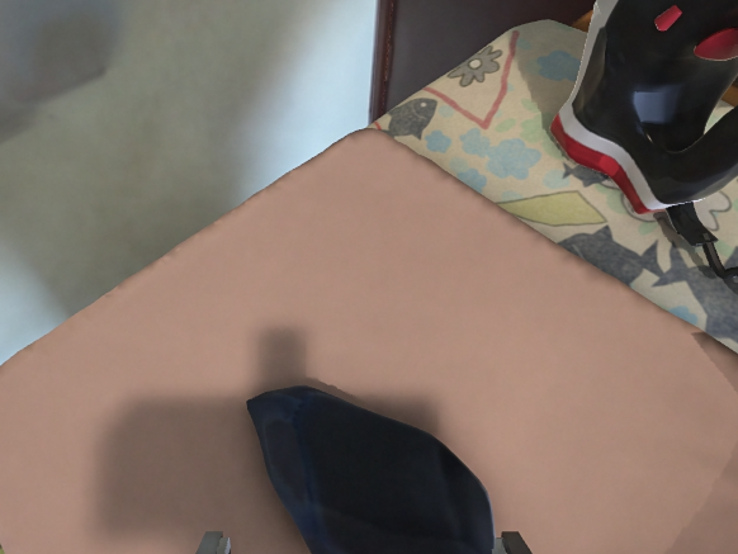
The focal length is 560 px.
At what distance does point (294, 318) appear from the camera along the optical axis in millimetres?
353

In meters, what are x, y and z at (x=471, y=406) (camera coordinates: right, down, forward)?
(0.058, 0.075, 0.330)

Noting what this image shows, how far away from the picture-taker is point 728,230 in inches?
16.28

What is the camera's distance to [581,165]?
44.0cm

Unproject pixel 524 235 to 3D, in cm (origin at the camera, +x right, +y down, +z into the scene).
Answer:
(10.6, -2.9, 39.7)

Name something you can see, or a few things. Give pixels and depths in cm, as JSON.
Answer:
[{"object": "small dark navy cloth", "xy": [373, 508], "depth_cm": 26.5}]

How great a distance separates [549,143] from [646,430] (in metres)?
0.227

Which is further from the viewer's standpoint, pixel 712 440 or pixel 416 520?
pixel 712 440

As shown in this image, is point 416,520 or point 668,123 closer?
point 416,520

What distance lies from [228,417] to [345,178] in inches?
7.62

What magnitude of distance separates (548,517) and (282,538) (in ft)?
0.456

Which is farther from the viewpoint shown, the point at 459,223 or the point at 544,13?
the point at 544,13

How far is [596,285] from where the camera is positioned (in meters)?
0.378

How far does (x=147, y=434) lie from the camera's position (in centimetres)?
30.9

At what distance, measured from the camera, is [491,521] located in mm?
273

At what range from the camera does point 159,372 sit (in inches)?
12.96

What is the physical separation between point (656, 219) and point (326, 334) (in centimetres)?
25.1

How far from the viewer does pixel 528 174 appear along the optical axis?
0.433m
